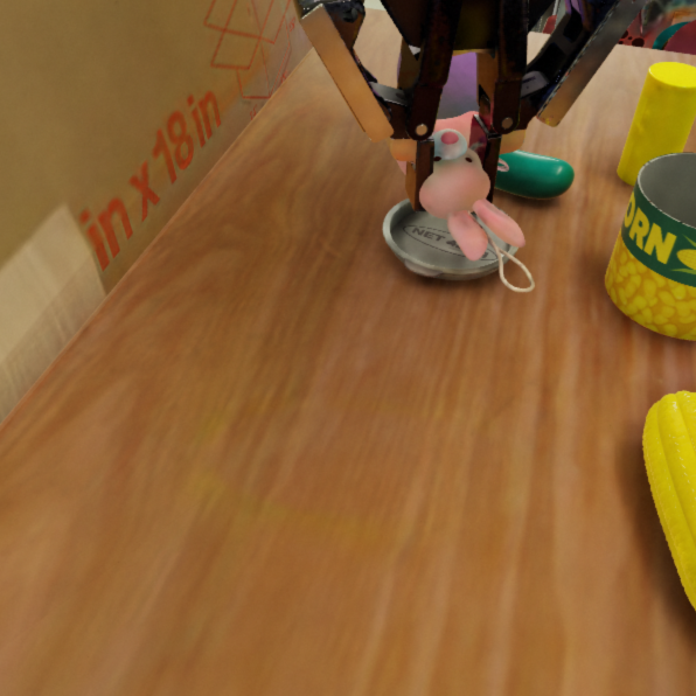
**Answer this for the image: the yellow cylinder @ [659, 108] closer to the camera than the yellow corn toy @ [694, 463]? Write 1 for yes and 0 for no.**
0

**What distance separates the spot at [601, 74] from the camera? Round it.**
Somewhere near 20 inches.

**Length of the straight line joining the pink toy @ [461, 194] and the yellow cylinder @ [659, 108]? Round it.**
Best guess: 5 inches.

